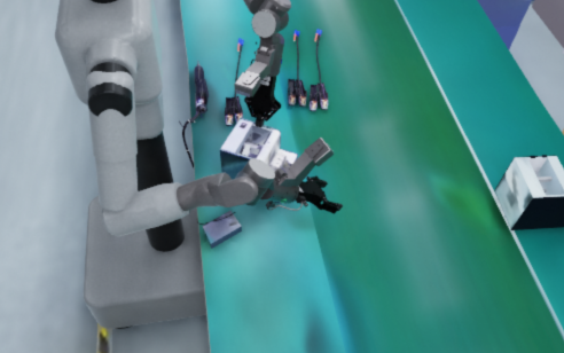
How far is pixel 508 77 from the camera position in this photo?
1775mm

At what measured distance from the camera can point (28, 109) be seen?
265.0 cm

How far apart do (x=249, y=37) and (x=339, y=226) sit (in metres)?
0.836

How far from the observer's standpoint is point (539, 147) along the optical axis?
157.5 cm

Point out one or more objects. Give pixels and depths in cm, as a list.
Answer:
- dark electric screwdriver (200,108): 158.7 cm
- screw feeder box (532,186): 127.7 cm
- flat adapter (221,226): 133.2 cm
- dark purple cable clamp (321,95): 168.7 cm

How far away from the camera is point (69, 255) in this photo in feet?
7.021

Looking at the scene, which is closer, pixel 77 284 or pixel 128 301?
pixel 128 301

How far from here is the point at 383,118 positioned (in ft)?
5.366

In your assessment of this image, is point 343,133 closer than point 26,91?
Yes

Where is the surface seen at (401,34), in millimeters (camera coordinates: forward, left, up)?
(1909, -438, 516)

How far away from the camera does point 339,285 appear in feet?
4.159

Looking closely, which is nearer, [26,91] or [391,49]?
[391,49]

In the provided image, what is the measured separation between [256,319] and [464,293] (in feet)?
1.689

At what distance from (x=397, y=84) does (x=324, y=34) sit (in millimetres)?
342

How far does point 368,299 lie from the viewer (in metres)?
1.247

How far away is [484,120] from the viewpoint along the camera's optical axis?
5.377 feet

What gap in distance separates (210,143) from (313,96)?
1.243 ft

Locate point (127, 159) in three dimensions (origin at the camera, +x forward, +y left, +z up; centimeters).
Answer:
(110.0, 32.3, 3.5)
